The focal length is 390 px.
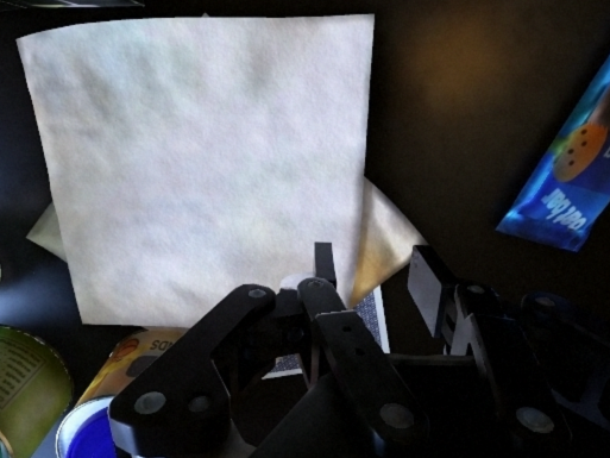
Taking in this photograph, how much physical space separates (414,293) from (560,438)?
97 mm

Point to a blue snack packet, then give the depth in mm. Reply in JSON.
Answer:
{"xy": [559, 181], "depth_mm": 200}

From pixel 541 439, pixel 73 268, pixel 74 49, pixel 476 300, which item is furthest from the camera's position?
pixel 73 268

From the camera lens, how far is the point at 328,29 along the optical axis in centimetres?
18.5

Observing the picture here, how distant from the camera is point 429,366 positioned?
0.10m

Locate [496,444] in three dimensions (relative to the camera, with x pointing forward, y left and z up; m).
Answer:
(0.075, -0.036, -0.040)

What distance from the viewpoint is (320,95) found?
0.19 metres

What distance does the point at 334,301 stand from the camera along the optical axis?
0.12 m

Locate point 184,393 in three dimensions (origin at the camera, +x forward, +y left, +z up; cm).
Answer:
(8.0, 2.5, -3.4)

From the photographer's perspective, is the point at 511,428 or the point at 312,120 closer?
the point at 511,428

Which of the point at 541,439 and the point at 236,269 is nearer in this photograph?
the point at 541,439

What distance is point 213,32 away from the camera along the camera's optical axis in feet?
0.60

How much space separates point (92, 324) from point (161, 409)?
0.19 m

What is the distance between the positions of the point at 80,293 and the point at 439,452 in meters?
0.22

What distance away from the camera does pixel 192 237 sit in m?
0.22

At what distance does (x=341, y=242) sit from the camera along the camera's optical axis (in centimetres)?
22.1

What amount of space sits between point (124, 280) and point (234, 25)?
0.15 metres

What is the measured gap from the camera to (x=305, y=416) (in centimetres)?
8.0

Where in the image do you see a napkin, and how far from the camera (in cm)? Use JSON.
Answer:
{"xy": [379, 231], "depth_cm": 22.3}
